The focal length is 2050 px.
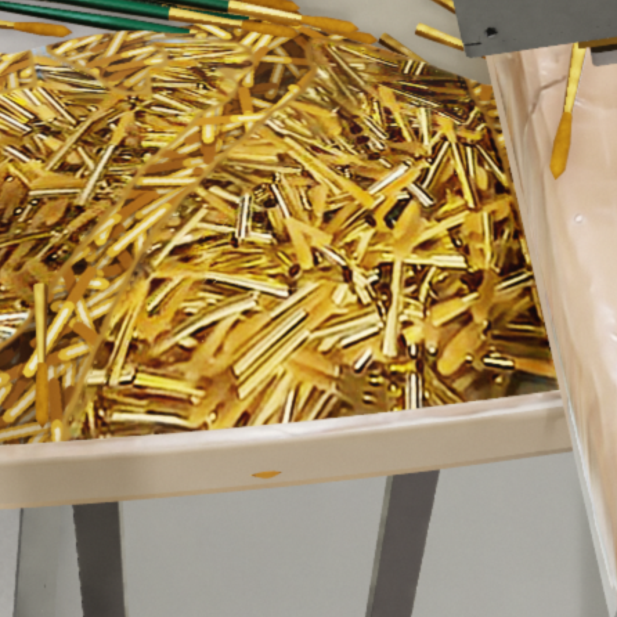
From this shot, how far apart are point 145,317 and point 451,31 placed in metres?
0.252

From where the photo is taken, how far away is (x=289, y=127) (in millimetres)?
971

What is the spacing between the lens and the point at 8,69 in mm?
1015

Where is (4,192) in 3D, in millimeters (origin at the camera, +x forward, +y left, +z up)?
(949, 141, 54)

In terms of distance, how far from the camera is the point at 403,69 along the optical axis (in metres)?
1.018

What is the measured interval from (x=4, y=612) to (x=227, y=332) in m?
0.314

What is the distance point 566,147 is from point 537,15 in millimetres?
118

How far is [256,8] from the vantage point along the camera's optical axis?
102.8 cm

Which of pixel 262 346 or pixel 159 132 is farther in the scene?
pixel 159 132

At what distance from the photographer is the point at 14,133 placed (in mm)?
975

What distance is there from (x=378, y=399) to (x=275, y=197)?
0.106 metres

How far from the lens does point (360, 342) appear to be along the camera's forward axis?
913 millimetres

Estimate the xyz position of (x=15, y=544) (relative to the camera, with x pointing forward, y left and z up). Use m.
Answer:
(1.159, 0.166, -0.134)

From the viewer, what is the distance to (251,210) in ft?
3.060

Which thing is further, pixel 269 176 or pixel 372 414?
pixel 269 176

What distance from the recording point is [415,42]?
104.7 centimetres
